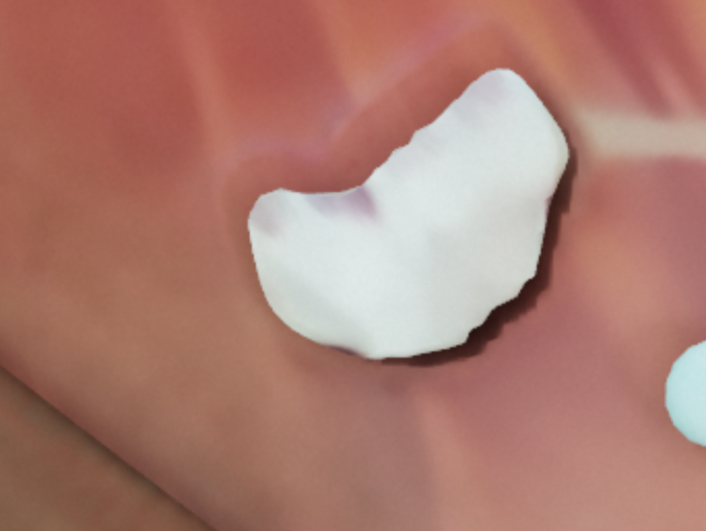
Tell me how far into the scene point x=605, y=509 sits, measured from the camera. Use m. Leave out the unit.

0.341

Does the gap between the lens and the white scrap at x=459, y=242 exceed 0.67 meters? Return a boolean.

False

Along the viewing direction, how far away is point x=193, y=451? Use m. Leave out the unit.

0.384

How far would I have to move to get from the white scrap at x=459, y=242 to point x=605, y=509 in a straight line? Use m. Leave out the unit.

0.068

What's the distance from my viewpoint to point x=290, y=27? Use m. Leave out the unit.

0.405

